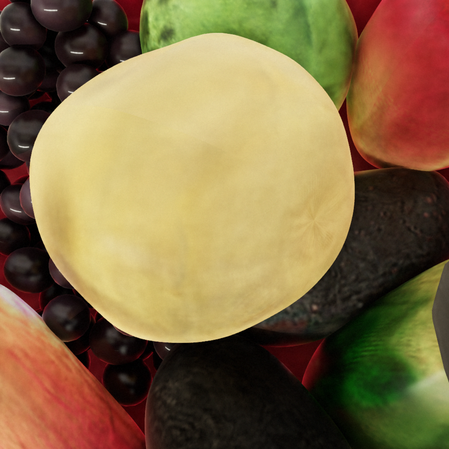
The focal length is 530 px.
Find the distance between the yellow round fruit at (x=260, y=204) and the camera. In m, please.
0.103 metres.
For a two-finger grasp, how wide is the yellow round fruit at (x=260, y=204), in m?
0.069 metres.
